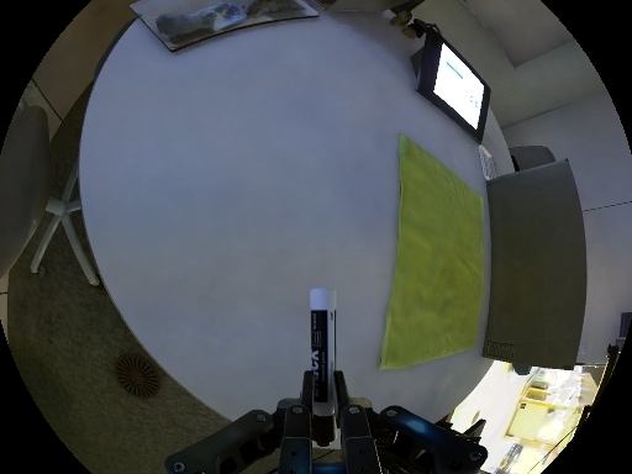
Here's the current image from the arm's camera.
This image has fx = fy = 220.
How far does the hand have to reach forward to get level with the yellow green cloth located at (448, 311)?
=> The forward distance from the fingertips along the approach axis to the yellow green cloth located at (448, 311) is 19.6 centimetres.
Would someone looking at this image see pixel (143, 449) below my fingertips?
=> Yes.
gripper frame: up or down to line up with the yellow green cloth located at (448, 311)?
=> For pointing at the yellow green cloth located at (448, 311), the required vertical shift in gripper coordinates is down.
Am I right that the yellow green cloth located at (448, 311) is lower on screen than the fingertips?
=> No.
